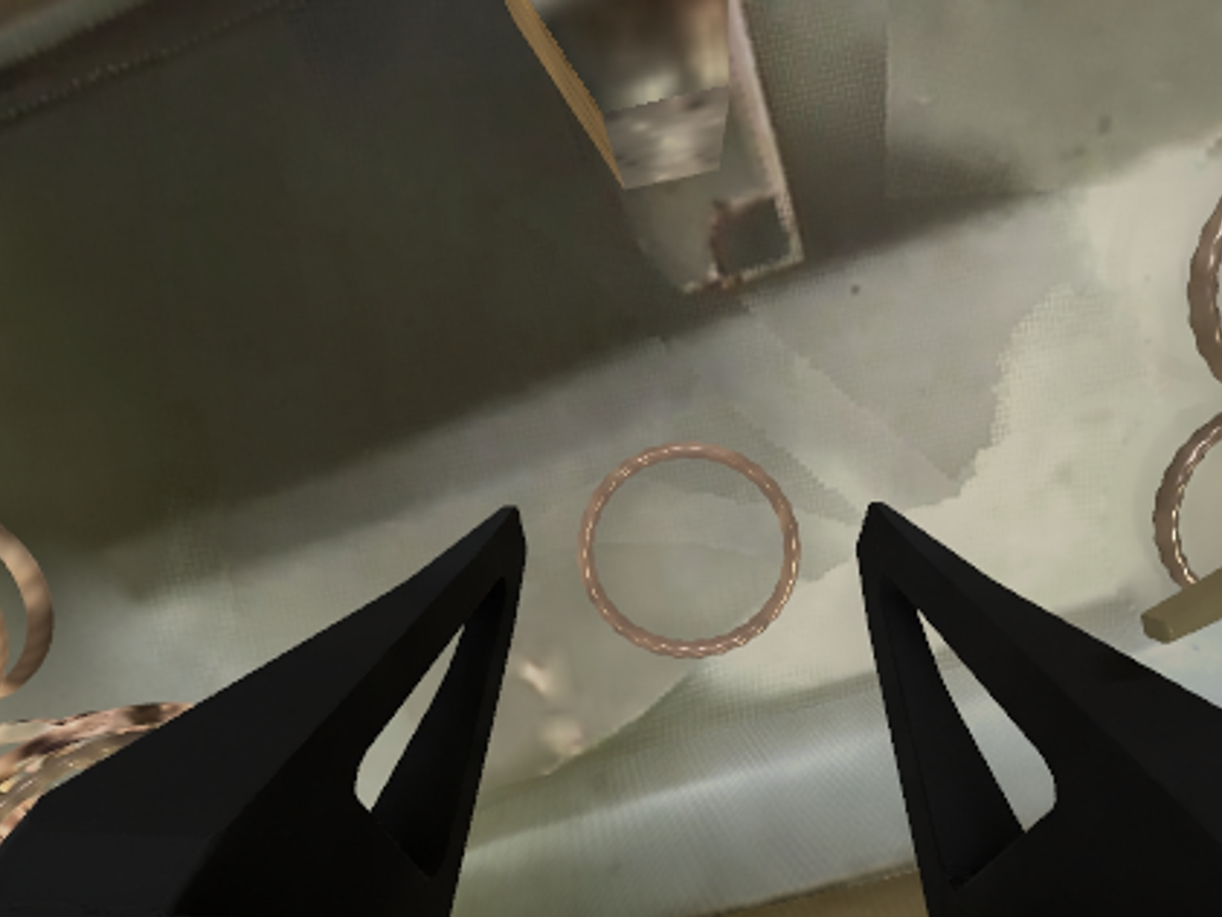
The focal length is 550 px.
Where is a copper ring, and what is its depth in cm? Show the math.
Position in the image: (741, 462)
Edge pixels: (578, 549), (800, 549)
Apparent size = 800 - 578 = 222 px
Physical size ≈ 5.5 cm
Distance from the camera = focal length · physical size / apparent size = 550 · 5.5 / 222 = 13.6 cm
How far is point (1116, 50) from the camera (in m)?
0.12
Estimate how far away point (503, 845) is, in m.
0.14
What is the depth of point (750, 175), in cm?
12.9
